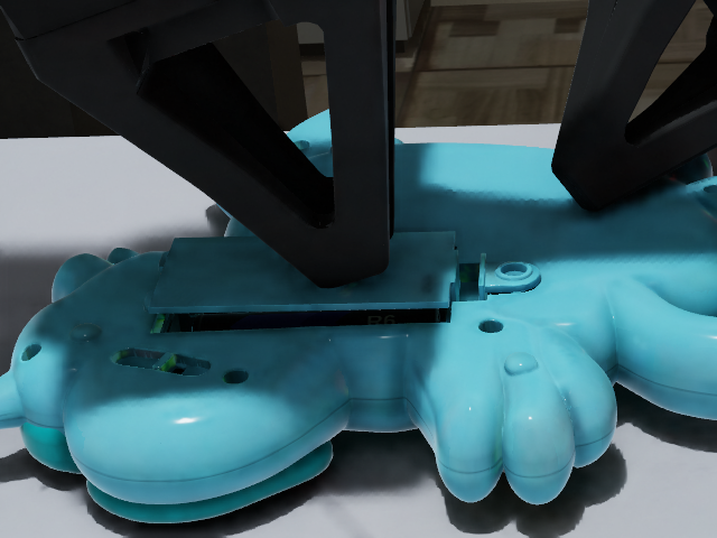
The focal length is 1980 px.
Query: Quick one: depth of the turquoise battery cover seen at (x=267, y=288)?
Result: 39.1 centimeters
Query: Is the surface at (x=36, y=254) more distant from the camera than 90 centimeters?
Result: no
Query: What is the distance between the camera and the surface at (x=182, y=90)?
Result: 37.2 centimeters
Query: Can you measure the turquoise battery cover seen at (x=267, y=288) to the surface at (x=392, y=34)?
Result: 5.6 centimeters
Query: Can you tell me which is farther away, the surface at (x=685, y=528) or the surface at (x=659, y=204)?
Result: the surface at (x=659, y=204)
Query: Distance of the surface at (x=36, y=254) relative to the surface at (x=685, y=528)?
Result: 19.1 centimeters
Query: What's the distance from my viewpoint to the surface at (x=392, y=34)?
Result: 37.9 centimeters
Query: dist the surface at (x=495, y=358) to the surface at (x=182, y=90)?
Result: 7.7 centimeters
